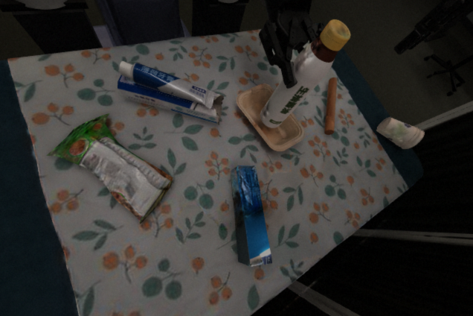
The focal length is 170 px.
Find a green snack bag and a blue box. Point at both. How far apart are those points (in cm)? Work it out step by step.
Green snack bag: at (115, 168), depth: about 32.3 cm
Blue box: at (248, 198), depth: about 35.0 cm
Gap in the image plane: about 26.9 cm
Depth gap = 35.0 - 32.3 = 2.7 cm
Straight-line distance = sqrt(gap in the image plane^2 + depth gap^2) = sqrt(26.9^2 + 2.7^2) = 27.0 cm
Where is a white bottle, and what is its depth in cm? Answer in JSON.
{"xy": [314, 65], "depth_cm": 26.8}
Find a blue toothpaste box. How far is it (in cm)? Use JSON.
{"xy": [210, 115], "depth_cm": 39.2}
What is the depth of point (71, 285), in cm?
28.2
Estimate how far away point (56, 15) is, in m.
0.411
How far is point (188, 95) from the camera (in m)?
0.357
